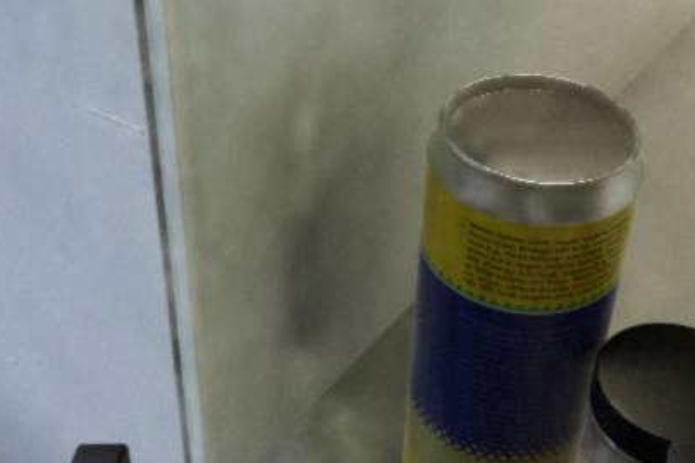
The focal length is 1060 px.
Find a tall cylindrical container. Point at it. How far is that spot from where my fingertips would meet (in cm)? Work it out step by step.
Where the fingertips would meet: pixel (397, 452), depth ≈ 16.6 cm
Tall cylindrical container: pixel (544, 288), depth ≈ 27.0 cm
Forward = object depth - fingertip depth = 27.0 - 16.6 = 10.4 cm
Right of the fingertips ≈ 3.9 cm
Down from the fingertips ≈ -1.3 cm
Straight-line distance = √(forward² + right² + down²) = √(10.4² + 3.9² + (-1.3)²) = 11.2 cm
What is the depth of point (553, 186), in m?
0.254
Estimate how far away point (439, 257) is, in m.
0.282
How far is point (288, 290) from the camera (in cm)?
34.0
